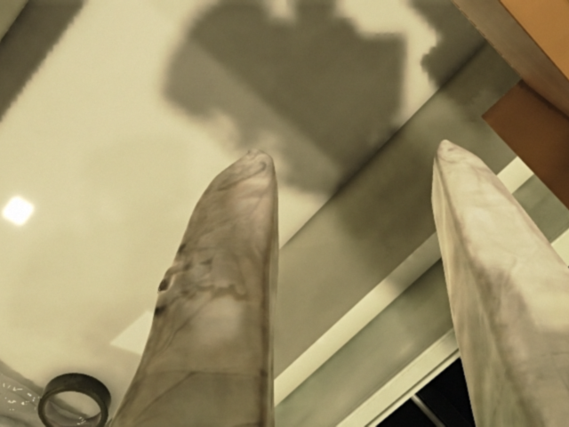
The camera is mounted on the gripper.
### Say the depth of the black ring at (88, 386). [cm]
58.9cm.

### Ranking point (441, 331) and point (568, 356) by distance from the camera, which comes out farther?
Point (441, 331).

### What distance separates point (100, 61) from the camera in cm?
46.9cm.

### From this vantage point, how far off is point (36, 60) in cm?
46.6cm.

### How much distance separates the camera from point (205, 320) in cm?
8.5cm.

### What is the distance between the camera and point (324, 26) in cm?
46.4cm.

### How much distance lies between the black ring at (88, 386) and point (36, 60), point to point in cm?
29.1cm.

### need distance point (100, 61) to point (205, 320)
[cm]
42.0cm.

